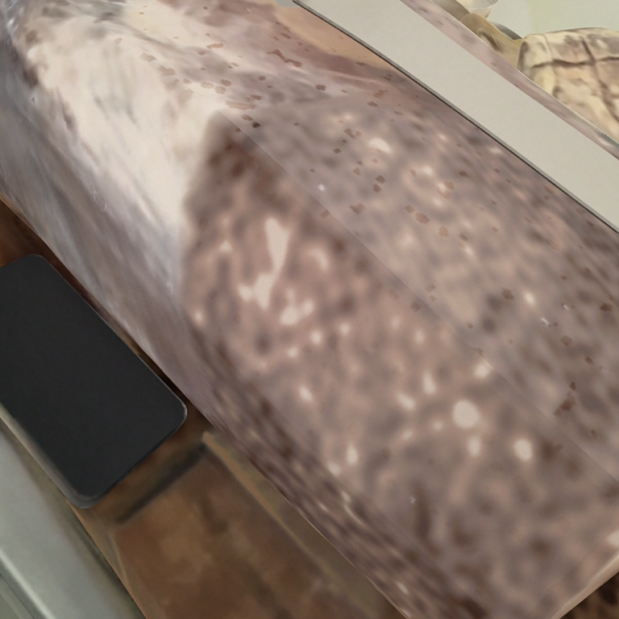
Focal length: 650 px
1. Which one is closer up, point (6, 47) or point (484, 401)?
point (484, 401)
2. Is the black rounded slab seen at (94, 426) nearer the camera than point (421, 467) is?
no
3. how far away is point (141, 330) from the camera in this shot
29.2 centimeters
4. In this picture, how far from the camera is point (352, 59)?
28.3 centimeters
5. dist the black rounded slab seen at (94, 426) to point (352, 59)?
21.3 centimeters
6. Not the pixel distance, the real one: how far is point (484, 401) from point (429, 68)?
14.4 centimeters
